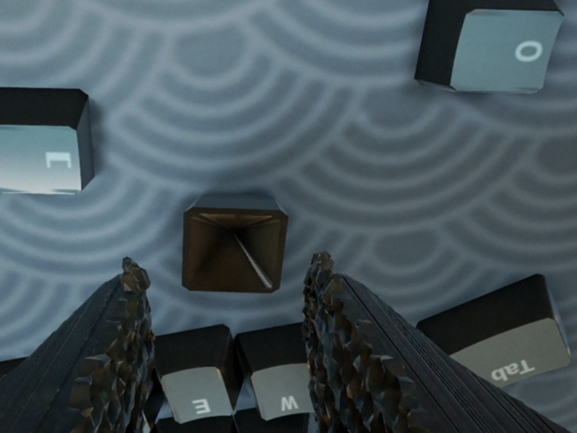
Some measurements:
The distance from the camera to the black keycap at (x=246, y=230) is 5 in.
